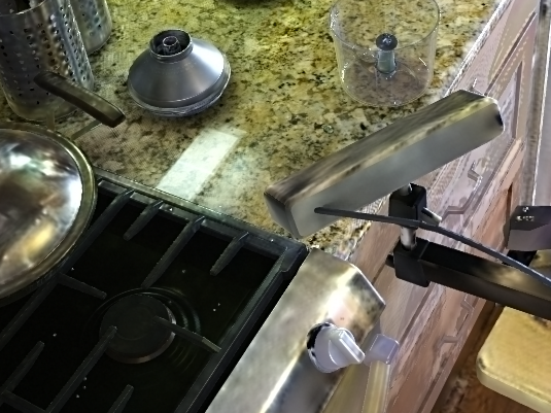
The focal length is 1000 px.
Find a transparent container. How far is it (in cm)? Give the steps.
Position in the image: (383, 76)
Edges: (333, 44), (435, 44)
Size in pixels = 435 - 333 = 102 px
True size ≈ 12.2 cm
Distance = focal length × true size / size in pixels = 1000 × 12.2 / 102 = 119.6 cm
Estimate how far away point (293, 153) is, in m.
1.224
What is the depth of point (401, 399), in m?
1.626
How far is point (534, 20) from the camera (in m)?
1.637
